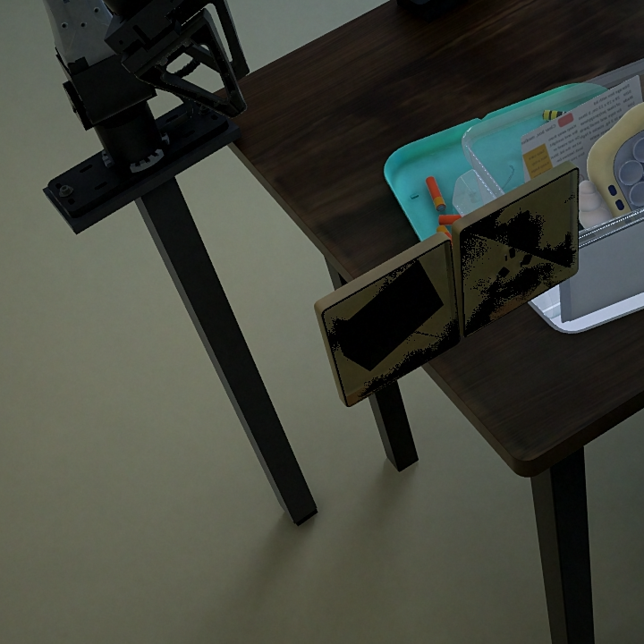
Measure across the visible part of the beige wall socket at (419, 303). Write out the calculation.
Physical size ≈ 17.5 cm
Endpoints: (328, 357), (578, 212)
Size in pixels = √((578 - 328)² + (357 - 212)²) = 289 px
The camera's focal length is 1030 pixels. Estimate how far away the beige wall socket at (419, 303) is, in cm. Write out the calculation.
Depth = focal length × physical size / size in pixels = 1030 × 17.5 / 289 = 62.4 cm
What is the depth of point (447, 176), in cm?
101.9
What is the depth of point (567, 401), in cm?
82.2
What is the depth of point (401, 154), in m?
1.038
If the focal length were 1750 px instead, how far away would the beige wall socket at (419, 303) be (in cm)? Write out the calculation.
Depth = focal length × physical size / size in pixels = 1750 × 17.5 / 289 = 106.0 cm
